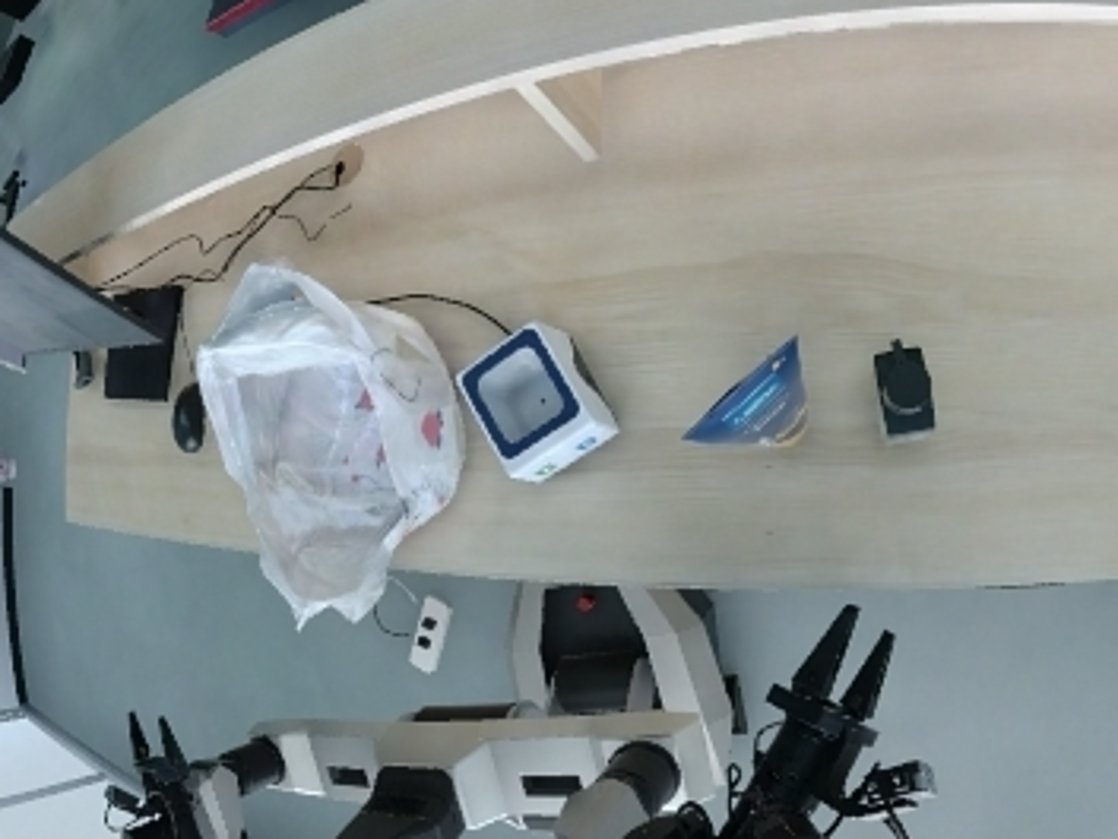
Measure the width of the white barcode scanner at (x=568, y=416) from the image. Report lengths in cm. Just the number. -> 10.7
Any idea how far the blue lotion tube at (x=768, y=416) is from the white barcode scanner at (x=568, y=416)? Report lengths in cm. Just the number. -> 19.4
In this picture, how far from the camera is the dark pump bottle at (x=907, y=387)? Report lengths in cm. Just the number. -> 41.7
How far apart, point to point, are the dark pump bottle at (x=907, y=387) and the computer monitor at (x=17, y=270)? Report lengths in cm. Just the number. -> 91.6
